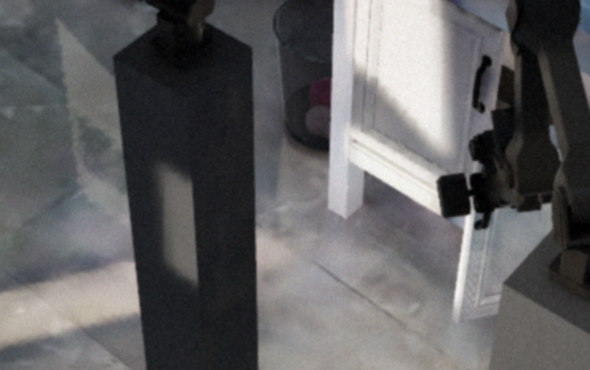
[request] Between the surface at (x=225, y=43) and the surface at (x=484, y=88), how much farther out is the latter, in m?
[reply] 0.34
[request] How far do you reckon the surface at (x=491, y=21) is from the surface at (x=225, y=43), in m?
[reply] 0.48
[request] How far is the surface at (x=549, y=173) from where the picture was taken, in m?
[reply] 1.99
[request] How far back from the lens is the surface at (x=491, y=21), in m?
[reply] 2.38
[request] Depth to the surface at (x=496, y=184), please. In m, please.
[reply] 2.11
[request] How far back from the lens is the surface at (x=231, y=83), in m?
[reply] 2.14
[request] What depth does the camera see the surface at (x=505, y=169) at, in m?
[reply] 2.01
